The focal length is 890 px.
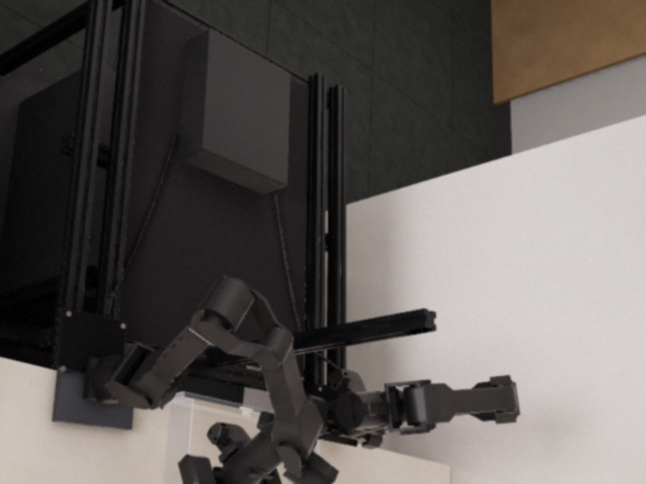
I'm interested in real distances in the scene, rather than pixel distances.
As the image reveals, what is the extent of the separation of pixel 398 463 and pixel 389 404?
653 millimetres

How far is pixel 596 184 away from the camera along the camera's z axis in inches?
84.64

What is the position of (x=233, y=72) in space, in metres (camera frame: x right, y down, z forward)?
(-0.175, -0.333, 1.750)

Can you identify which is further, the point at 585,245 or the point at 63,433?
the point at 585,245

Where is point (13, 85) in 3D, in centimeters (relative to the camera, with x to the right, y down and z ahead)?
(-70.0, -35.5, 202.0)

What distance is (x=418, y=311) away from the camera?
1.346 metres

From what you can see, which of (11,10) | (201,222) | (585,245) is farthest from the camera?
(11,10)

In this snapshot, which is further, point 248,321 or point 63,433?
point 248,321

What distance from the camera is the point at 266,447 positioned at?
132.0cm

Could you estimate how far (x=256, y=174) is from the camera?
5.741ft

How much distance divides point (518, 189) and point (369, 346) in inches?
23.03

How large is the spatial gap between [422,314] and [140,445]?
522mm

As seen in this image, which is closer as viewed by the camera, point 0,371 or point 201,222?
point 0,371

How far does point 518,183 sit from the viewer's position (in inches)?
90.65

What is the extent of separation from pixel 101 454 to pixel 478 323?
111.9 centimetres

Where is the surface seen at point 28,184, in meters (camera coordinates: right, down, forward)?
(-0.625, -0.123, 1.898)

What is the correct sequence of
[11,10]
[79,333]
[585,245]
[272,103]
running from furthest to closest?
[11,10], [585,245], [272,103], [79,333]

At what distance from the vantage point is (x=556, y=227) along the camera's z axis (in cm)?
218.3

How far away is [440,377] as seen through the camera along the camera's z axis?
2263 millimetres

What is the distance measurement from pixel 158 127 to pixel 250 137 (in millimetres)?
185

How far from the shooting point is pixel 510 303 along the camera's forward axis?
86.59 inches

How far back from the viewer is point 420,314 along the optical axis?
134.2 cm

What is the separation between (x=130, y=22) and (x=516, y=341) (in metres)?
1.161
